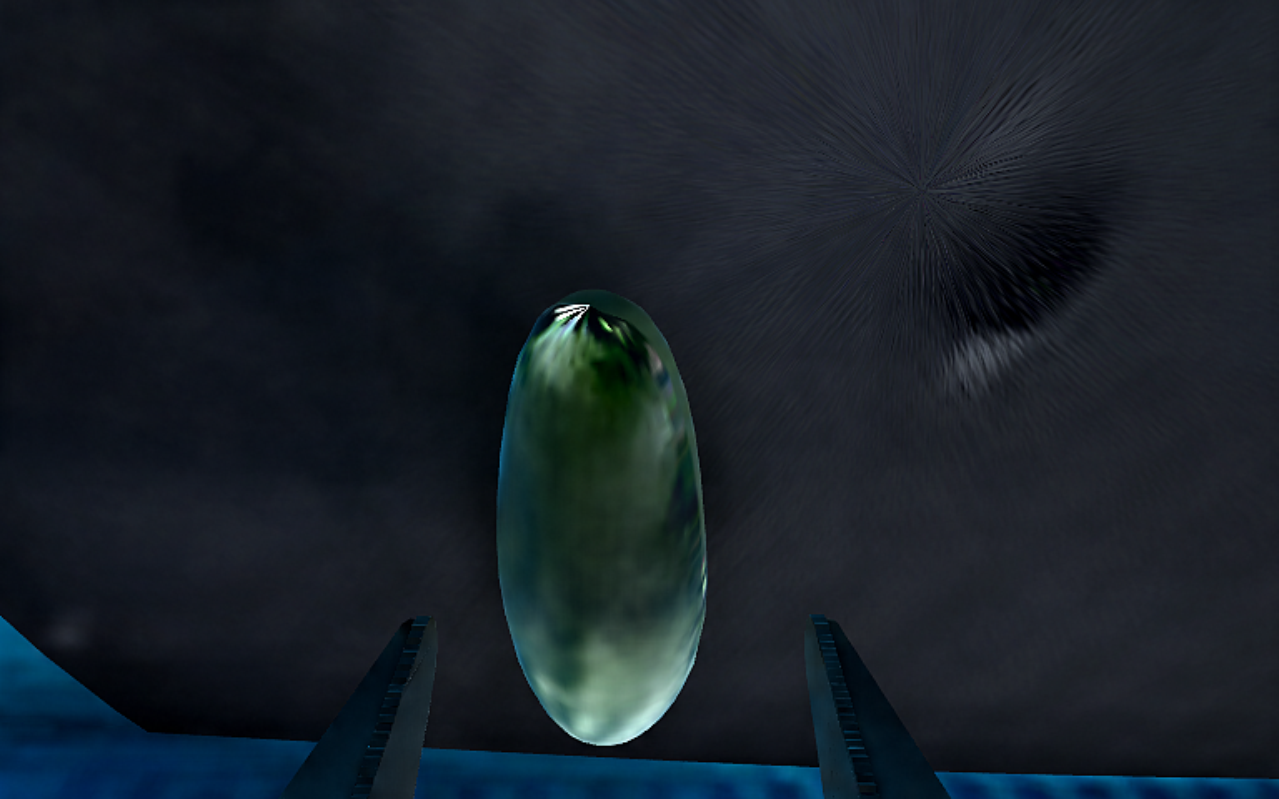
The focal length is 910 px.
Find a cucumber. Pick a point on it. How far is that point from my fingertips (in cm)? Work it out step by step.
Where the fingertips would meet: at (620, 624), depth: about 11.1 cm
Cucumber: at (600, 440), depth: about 8.9 cm
Forward = object depth - fingertip depth = 8.9 - 11.1 = -2.2 cm
Right of the fingertips: about -0.2 cm
Down from the fingertips: about -2.3 cm
Straight-line distance = sqrt(forward^2 + right^2 + down^2) = sqrt((-2.2)^2 + (-0.2)^2 + (-2.3)^2) = 3.2 cm
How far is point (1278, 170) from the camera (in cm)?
10.9
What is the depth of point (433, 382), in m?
0.122
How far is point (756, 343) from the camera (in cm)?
12.0
